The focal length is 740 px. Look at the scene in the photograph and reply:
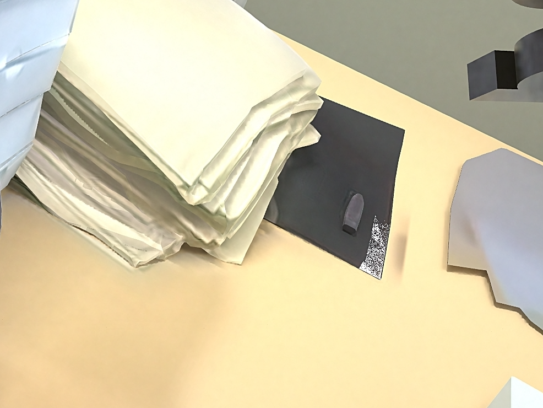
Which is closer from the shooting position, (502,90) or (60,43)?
(502,90)

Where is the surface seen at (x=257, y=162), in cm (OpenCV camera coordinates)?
(-1.1, -3.2, 57.5)

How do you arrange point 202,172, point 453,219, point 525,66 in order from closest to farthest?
1. point 525,66
2. point 202,172
3. point 453,219

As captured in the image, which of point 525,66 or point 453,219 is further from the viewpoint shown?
point 453,219

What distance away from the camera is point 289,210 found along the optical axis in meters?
0.66

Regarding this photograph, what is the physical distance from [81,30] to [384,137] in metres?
0.46

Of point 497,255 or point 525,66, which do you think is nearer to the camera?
point 525,66

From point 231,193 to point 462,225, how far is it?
31.6cm

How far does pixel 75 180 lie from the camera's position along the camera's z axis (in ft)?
1.74

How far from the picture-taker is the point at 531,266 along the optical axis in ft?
2.52

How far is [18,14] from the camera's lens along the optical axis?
39.7cm

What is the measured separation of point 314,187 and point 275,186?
10.0 centimetres

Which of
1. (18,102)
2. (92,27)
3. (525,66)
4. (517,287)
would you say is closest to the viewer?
(525,66)

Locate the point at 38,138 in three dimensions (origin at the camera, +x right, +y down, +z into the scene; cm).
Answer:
(-16.5, -4.6, 52.5)

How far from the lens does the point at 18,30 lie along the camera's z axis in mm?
407

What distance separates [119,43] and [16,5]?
0.587 ft

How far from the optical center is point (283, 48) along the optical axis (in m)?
0.74

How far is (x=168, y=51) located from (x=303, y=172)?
8.00 inches

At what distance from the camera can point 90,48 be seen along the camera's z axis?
1.772ft

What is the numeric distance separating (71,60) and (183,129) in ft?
0.30

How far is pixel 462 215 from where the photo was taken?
79.6cm

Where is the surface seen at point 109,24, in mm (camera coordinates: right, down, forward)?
(-127, -141, 580)

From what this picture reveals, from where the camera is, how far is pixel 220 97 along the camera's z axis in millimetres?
572
